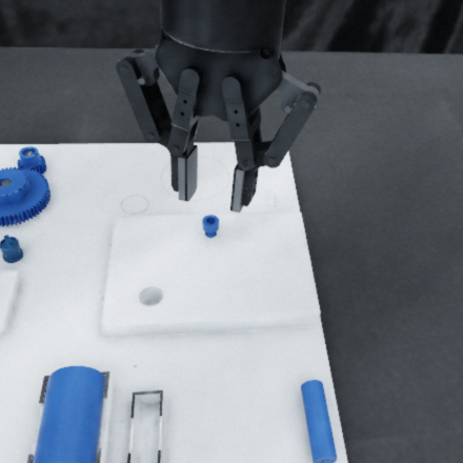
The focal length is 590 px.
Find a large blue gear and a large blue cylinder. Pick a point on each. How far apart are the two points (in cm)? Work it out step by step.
Large blue gear: at (31, 202), depth ≈ 47.9 cm
Large blue cylinder: at (65, 433), depth ≈ 32.2 cm
Offset across the image ≈ 15.5 cm
Depth offset = 47.9 - 32.2 = 15.7 cm
Straight-line distance = √(offset across the image² + depth offset²) = √(15.5² + 15.7²) = 22.1 cm
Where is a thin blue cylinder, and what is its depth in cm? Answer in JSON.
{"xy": [319, 428], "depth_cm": 35.6}
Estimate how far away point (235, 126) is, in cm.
38.3
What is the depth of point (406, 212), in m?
0.534
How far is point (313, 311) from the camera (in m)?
0.420
